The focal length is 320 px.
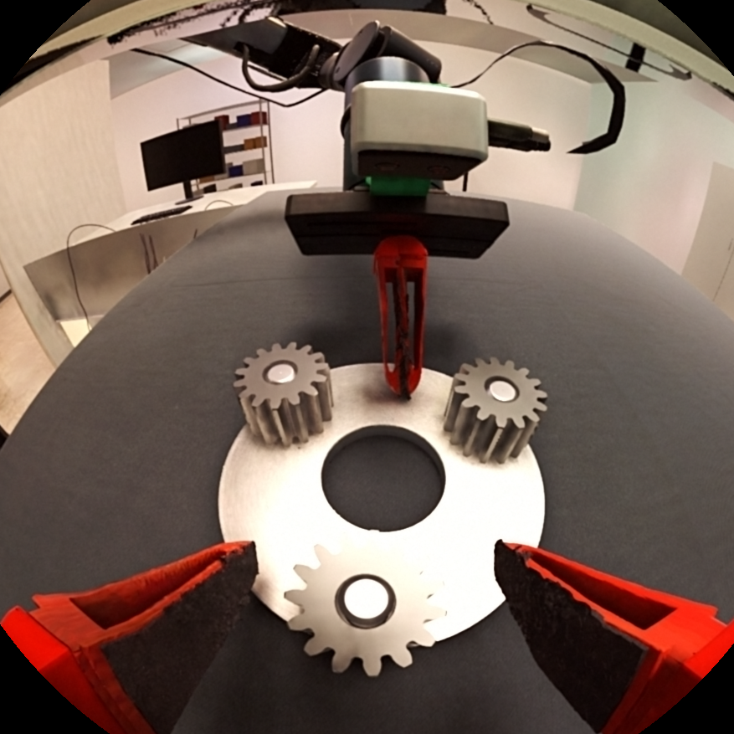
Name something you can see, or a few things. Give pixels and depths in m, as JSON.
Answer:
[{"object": "planetary gear", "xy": [406, 600], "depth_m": 0.065}]

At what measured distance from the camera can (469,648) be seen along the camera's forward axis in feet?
0.241

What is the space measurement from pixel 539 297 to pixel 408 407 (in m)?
0.193

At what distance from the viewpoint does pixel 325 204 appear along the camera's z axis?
13.0cm

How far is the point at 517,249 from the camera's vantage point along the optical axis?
1.161 ft

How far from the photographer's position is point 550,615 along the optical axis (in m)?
0.039

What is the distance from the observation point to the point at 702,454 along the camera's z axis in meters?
0.115

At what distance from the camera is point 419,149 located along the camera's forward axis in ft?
0.244

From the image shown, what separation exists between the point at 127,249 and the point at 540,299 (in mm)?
1446

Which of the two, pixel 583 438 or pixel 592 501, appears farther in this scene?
pixel 583 438

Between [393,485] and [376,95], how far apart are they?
0.141 m

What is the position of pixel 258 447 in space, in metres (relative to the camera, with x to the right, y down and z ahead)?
(-0.048, 0.036, 0.131)

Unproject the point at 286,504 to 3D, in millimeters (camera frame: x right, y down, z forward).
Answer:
(-31, 53, 111)

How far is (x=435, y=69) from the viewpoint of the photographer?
15.3 centimetres

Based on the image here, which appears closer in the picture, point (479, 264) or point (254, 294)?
point (254, 294)

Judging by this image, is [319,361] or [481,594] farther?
[319,361]

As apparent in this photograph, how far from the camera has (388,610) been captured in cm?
6.3

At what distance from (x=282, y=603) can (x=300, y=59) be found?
513 mm
